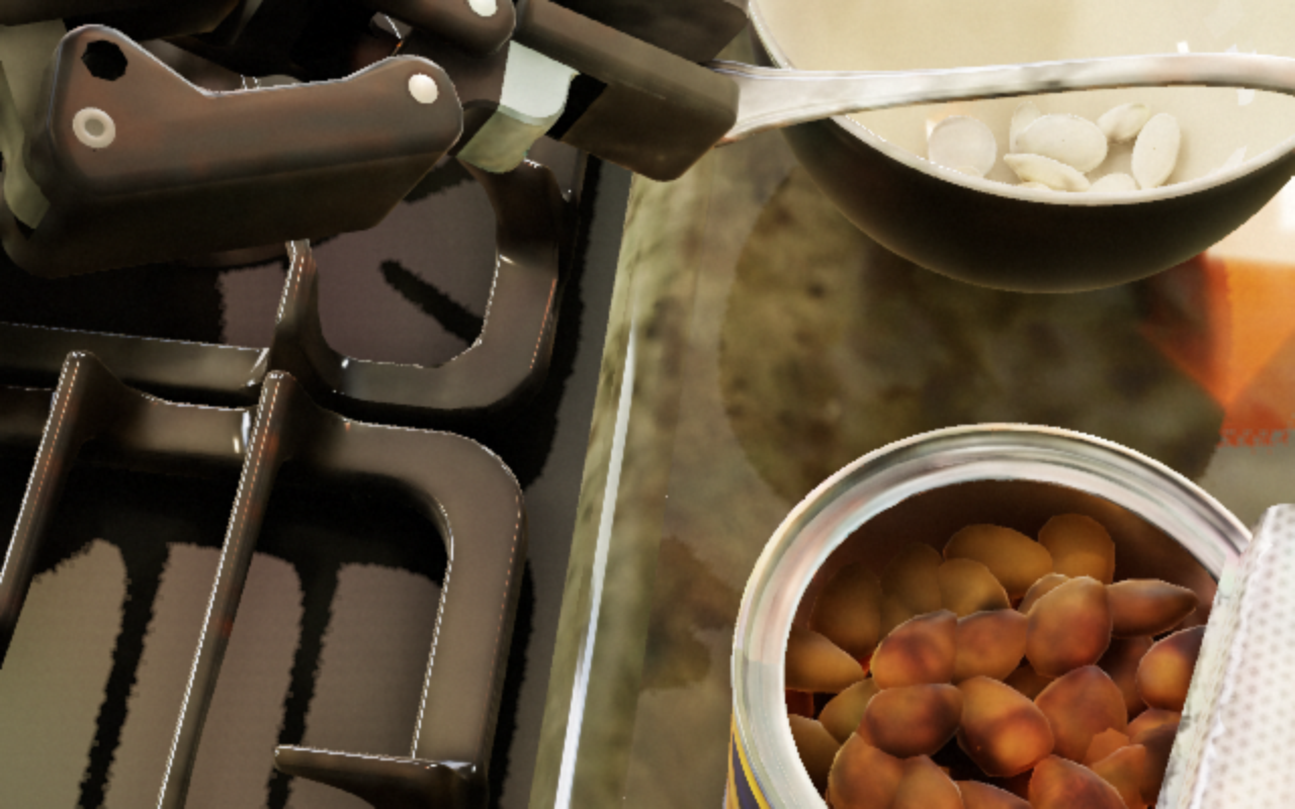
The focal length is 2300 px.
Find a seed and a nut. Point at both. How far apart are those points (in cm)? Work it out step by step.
Seed: at (1047, 140), depth: about 44.3 cm
Nut: at (1073, 727), depth: about 33.8 cm
Offset across the image: about 9.9 cm
Depth offset = 44.3 - 33.8 = 10.5 cm
Total distance = sqrt(offset across the image^2 + depth offset^2) = sqrt(9.9^2 + 10.5^2) = 14.4 cm
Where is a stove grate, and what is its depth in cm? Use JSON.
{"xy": [264, 454], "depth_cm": 55.3}
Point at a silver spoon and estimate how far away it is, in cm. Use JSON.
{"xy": [769, 104], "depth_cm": 35.6}
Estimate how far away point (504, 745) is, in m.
0.573
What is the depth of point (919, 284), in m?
0.443
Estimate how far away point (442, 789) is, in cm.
51.1
